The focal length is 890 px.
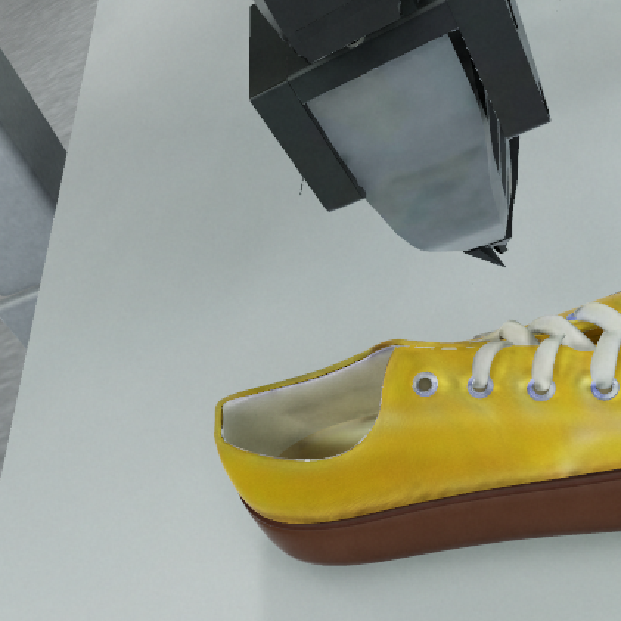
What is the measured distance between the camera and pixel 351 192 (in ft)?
0.555

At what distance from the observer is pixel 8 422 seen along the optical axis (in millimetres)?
1696

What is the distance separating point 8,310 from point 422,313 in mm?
494

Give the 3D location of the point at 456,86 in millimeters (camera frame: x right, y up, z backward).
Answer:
(22, 34, -155)

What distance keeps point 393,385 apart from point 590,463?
0.211 feet

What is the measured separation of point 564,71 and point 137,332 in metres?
0.252

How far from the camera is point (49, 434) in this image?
0.444m

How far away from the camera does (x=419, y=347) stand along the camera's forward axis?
0.977ft

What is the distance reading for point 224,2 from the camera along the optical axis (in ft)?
2.390

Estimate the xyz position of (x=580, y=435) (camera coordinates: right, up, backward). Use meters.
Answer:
(0.082, -0.040, -0.291)

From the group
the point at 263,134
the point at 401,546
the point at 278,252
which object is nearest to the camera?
the point at 401,546

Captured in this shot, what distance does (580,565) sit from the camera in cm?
30.4

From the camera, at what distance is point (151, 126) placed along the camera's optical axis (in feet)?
2.089

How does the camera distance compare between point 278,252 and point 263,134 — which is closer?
point 278,252

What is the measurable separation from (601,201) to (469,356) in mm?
157

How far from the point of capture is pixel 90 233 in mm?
568

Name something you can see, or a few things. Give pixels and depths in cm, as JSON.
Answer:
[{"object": "yellow sneaker", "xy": [615, 440], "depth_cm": 28.9}]
